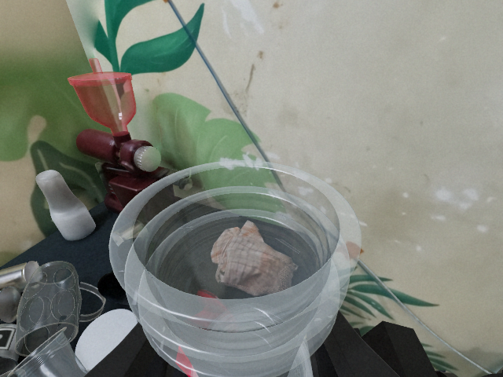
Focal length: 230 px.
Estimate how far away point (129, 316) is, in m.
0.365
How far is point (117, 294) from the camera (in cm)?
39.2
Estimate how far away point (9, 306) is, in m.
0.389
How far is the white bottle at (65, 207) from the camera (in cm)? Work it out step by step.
Real size ≈ 15.1 cm
Edge pixels: (50, 179), (82, 237)
Size in pixels = √((82 − 50)² + (237 − 179)²) = 66 px
Depth = focal length × real size ÷ size in pixels = 230 × 15.1 ÷ 66 = 52.6 cm
